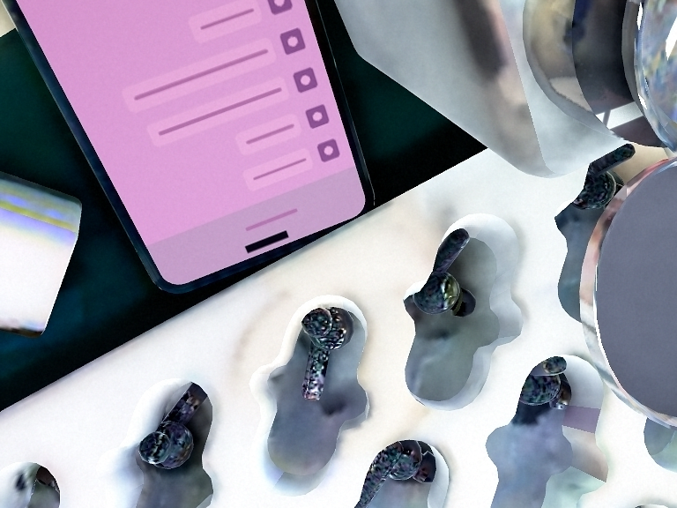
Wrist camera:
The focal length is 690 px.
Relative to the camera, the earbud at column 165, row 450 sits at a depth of 0.213 m.
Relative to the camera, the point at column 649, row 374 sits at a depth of 0.097 m.
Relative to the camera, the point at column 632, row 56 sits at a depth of 0.085 m.
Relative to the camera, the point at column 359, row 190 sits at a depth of 0.222 m.
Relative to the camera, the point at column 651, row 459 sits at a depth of 0.188 m.
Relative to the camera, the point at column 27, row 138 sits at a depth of 0.197 m.
